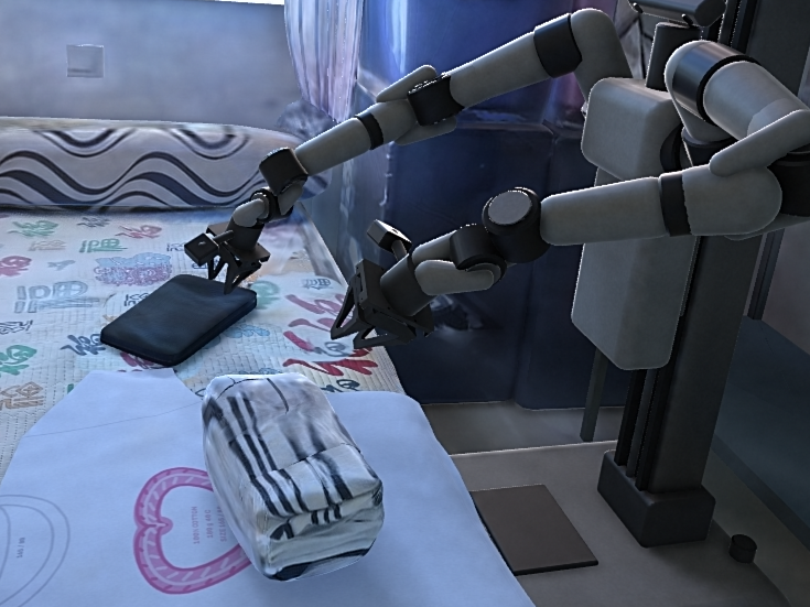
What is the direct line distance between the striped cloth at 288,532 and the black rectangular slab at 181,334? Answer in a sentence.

The distance separating the striped cloth at 288,532 and the black rectangular slab at 181,334 is roughly 59.3 cm.

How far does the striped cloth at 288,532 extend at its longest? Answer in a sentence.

The maximum extent of the striped cloth at 288,532 is roughly 28.1 cm.

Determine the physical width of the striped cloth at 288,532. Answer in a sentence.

In reality, the striped cloth at 288,532 is 17.6 cm wide.

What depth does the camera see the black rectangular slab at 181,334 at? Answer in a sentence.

The range from the camera to the black rectangular slab at 181,334 is 145.2 cm.

